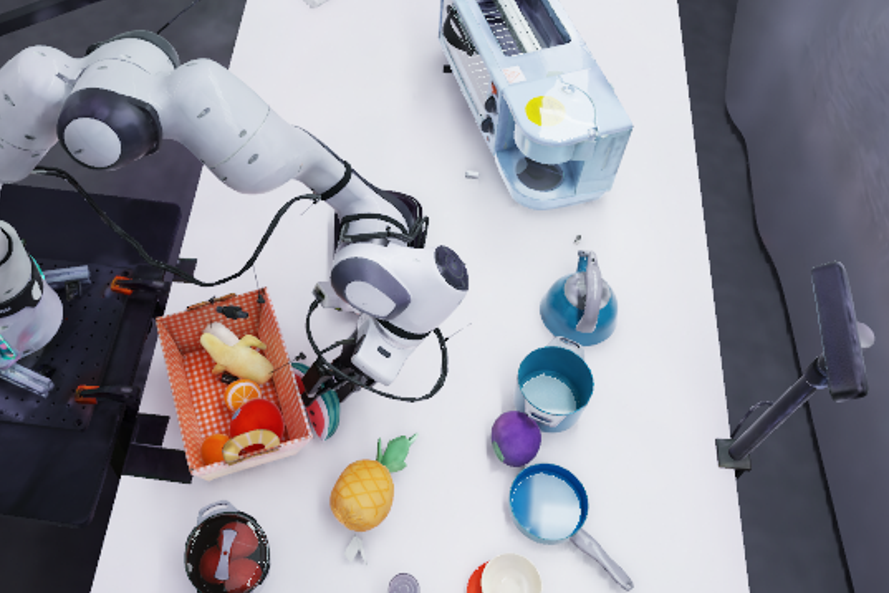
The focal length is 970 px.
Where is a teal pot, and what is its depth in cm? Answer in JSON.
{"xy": [560, 380], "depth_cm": 154.2}
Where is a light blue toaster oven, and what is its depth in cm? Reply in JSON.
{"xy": [509, 86], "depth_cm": 164.0}
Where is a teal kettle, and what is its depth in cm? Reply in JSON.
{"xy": [590, 322], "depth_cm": 151.5}
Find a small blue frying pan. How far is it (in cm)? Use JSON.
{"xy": [565, 507], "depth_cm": 142.0}
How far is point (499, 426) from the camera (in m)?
1.44
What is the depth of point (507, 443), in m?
1.43
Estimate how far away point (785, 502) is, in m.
2.19
